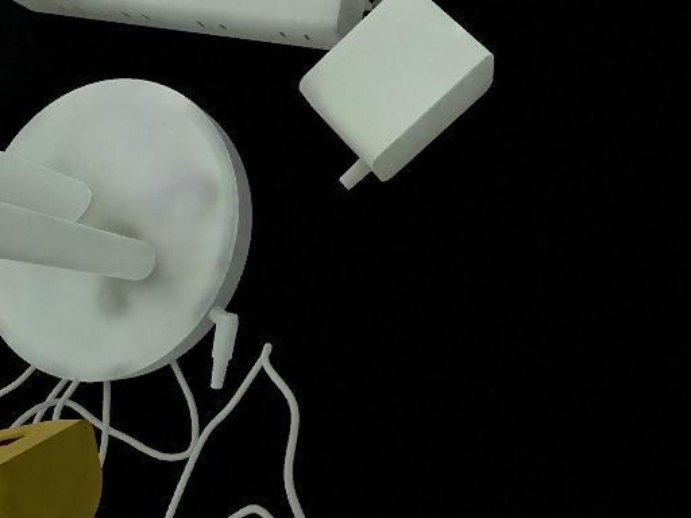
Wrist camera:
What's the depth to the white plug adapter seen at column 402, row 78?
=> About 0.210 meters
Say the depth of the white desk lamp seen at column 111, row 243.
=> About 0.215 meters
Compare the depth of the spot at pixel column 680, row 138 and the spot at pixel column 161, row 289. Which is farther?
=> The spot at pixel column 161, row 289
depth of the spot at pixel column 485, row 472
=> About 0.208 meters
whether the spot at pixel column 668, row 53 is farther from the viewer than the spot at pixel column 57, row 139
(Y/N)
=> N
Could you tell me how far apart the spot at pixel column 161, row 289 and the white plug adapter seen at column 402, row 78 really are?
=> About 0.142 meters
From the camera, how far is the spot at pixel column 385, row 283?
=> About 0.230 meters
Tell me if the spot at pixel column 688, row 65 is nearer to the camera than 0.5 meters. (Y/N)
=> Y
